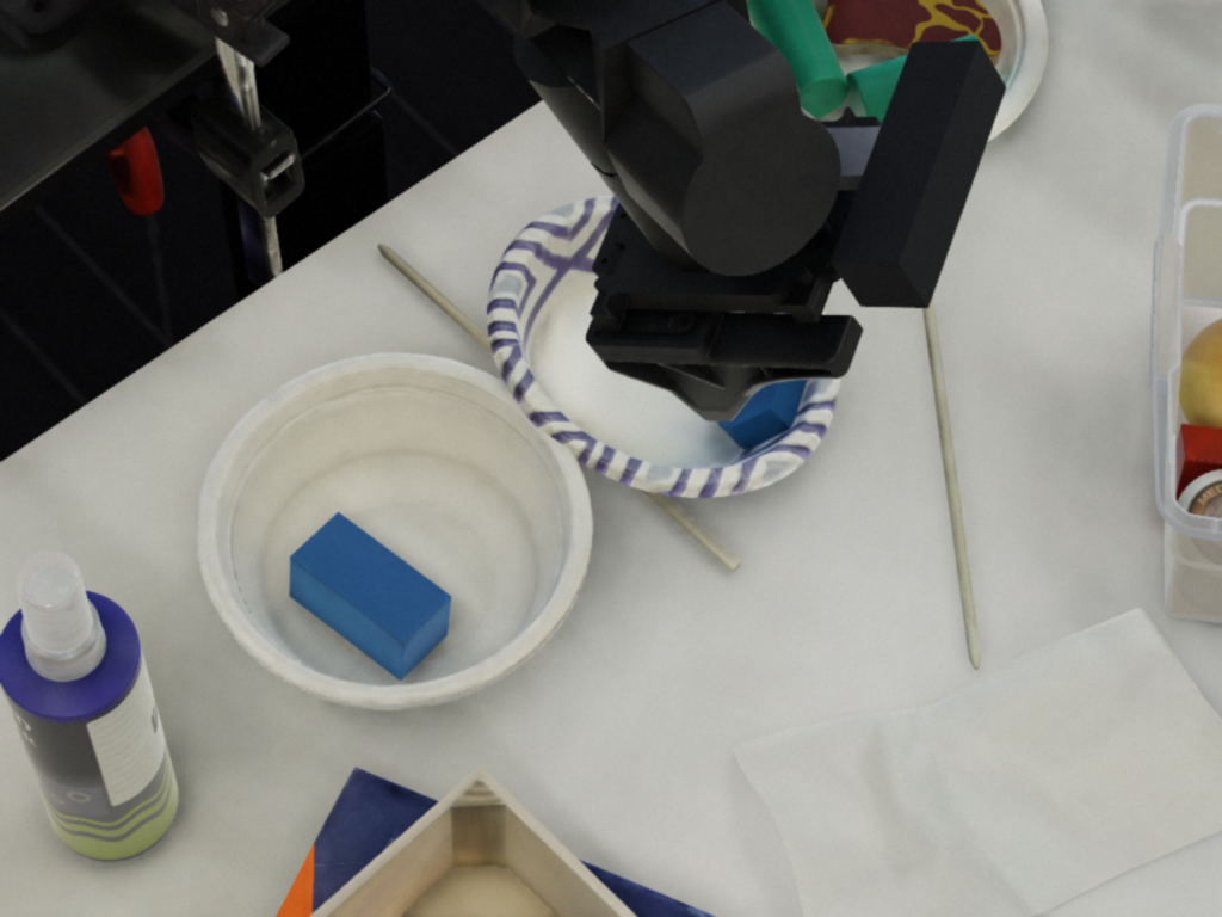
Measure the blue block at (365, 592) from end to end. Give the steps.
Real size ≈ 6.7 cm
Edges: (302, 544), (435, 645)
Size in pixels = √((435 - 302)² + (645 - 544)²) = 167 px
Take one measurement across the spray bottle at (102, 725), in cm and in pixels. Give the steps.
Real size ≈ 5.0 cm
Edges: (23, 747), (158, 711)
Size in pixels = √((158 - 23)² + (747 - 711)²) = 140 px
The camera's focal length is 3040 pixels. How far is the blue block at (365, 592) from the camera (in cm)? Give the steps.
Distance = focal length × real size / size in pixels = 3040 × 6.7 / 167 = 122.0 cm
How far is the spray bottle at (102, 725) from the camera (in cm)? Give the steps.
Distance = focal length × real size / size in pixels = 3040 × 5.0 / 140 = 108.6 cm
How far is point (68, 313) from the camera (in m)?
2.183
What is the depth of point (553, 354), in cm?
127.3
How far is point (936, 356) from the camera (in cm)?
129.9
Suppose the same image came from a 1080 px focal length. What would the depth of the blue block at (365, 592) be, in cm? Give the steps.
Distance = focal length × real size / size in pixels = 1080 × 6.7 / 167 = 43.3 cm
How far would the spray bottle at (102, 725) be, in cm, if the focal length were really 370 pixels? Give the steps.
Distance = focal length × real size / size in pixels = 370 × 5.0 / 140 = 13.2 cm
